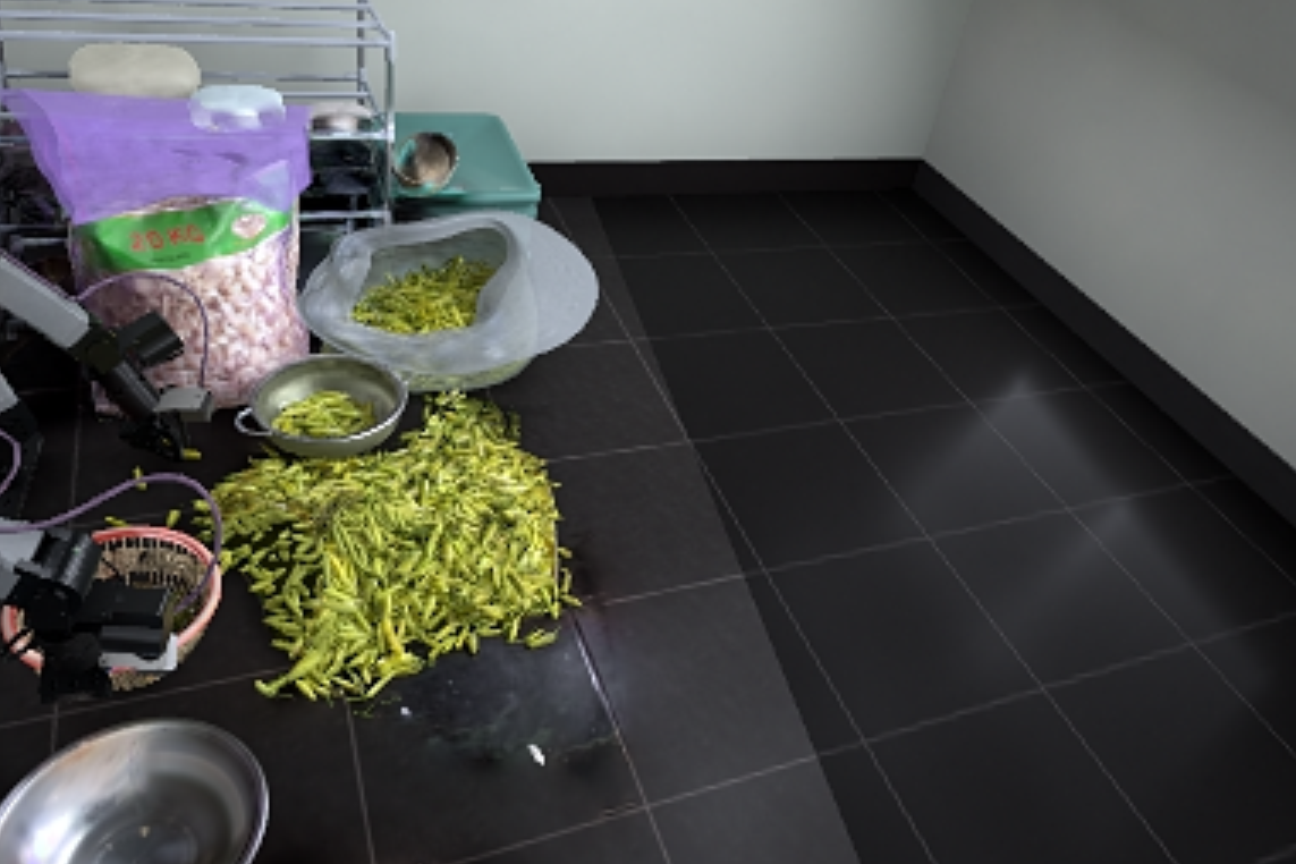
How broad is the plastic bag seen at (562, 297)?
a: 32 centimeters
b: 22 centimeters
=> a
Tell me if the metal colander would slide into a 10 centimeters opening without touching the sides.
a: No
b: Yes
=> a
What is the distance between the camera and the rack seen at (205, 39)?
a: 88 centimeters
b: 173 centimeters
=> b
how big is the plastic bag seen at (562, 297) lengthwise
a: 12 centimeters
b: 25 centimeters
c: 52 centimeters
=> c
